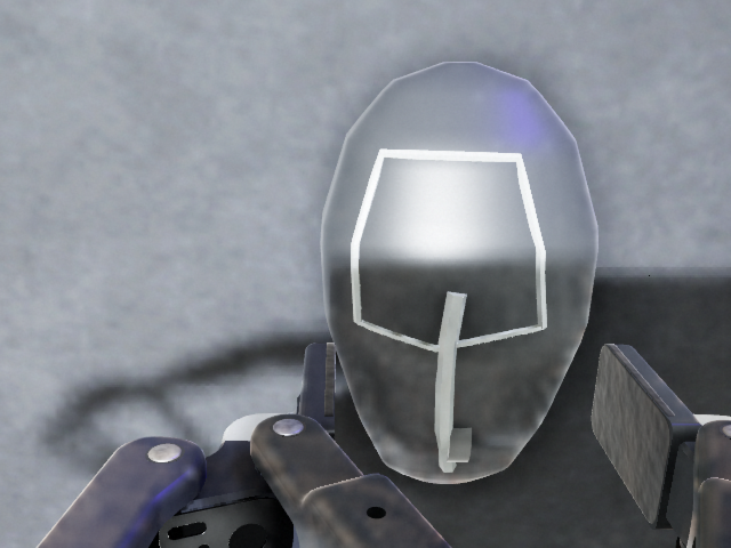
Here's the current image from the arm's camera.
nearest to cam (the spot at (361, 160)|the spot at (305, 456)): spot at (305, 456)
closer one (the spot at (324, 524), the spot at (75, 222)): spot at (324, 524)
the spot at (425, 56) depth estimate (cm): 20.7
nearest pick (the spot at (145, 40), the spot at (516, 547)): spot at (145, 40)
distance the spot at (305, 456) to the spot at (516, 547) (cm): 17.2
